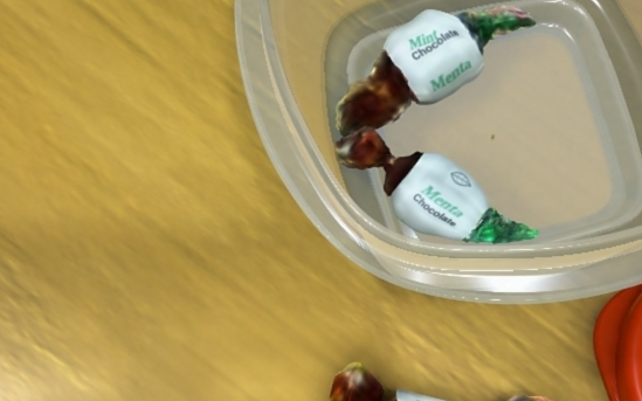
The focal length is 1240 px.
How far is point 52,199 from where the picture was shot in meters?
0.324

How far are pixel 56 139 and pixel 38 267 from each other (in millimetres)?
35

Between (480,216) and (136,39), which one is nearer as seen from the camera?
(480,216)

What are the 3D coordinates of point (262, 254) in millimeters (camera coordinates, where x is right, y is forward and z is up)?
(-15, 318, -14)

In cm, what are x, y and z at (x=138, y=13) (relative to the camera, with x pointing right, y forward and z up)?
(-5.0, 34.3, 5.1)

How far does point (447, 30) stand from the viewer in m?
0.315

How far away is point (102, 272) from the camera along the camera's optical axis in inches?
12.47

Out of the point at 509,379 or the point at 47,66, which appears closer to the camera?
the point at 509,379

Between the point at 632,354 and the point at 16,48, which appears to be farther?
the point at 16,48

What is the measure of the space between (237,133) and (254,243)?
1.23 inches

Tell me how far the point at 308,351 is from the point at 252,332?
1.5 centimetres

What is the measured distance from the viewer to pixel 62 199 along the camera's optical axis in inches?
12.76

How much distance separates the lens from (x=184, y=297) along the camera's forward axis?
0.314 metres

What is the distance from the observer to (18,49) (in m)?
0.340

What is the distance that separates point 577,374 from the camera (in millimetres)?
305

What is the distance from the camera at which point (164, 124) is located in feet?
1.087

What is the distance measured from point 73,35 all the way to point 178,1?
0.030 m
